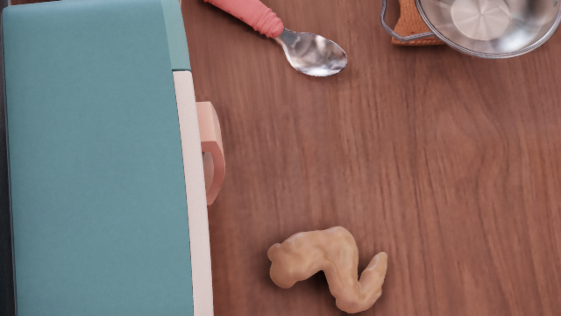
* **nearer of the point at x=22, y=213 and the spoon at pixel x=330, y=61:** the point at x=22, y=213
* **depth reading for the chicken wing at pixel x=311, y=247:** 36.9 inches
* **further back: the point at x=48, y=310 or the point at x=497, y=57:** the point at x=497, y=57
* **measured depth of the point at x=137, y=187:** 31.7 inches
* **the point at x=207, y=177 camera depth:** 36.2 inches
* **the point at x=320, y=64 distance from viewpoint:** 39.9 inches
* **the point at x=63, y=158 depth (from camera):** 31.8 inches
